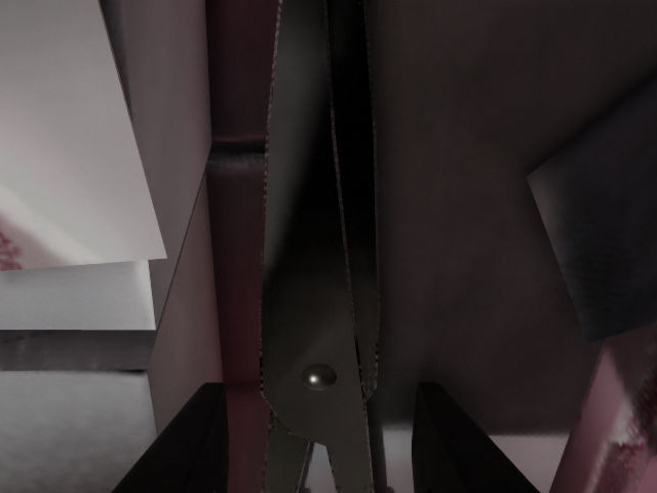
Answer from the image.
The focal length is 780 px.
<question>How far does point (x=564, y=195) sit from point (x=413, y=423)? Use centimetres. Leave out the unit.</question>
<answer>4.8</answer>
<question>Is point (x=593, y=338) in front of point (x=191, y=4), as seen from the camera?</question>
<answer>yes</answer>
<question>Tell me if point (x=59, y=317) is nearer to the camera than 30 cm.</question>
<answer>yes</answer>
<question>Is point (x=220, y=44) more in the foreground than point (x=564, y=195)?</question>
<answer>no</answer>
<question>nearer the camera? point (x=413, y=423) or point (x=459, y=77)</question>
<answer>point (x=459, y=77)</answer>
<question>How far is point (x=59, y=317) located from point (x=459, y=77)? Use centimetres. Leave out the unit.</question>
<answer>7.3</answer>
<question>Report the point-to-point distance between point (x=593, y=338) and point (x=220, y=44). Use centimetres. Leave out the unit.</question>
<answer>11.5</answer>
